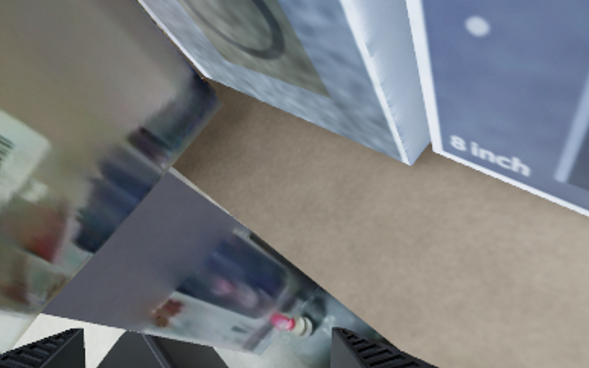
### Which is closer to the camera if you compare the surface at (x=96, y=53) and the surface at (x=180, y=329)? Reply in plain English.
The surface at (x=96, y=53) is closer.

### Which of these is closer to the viewer: the surface at (x=210, y=225) or the brown cardboard box seen at (x=37, y=119)? Reply in plain English.
Pretty sure it's the brown cardboard box seen at (x=37, y=119).

### So how far away from us is the surface at (x=181, y=189) in this picture? Reply in plain English.
Roughly 49.4 cm from the viewpoint.

### Range to the surface at (x=270, y=272)? Reply in plain English.
74.5 cm or so.

### How distant is the surface at (x=256, y=317) from the brown cardboard box seen at (x=37, y=119)? Reply in plain English.
approx 64.3 cm

### need distance the surface at (x=210, y=225) to the surface at (x=270, y=272)
Reply in plain English.
23.1 cm

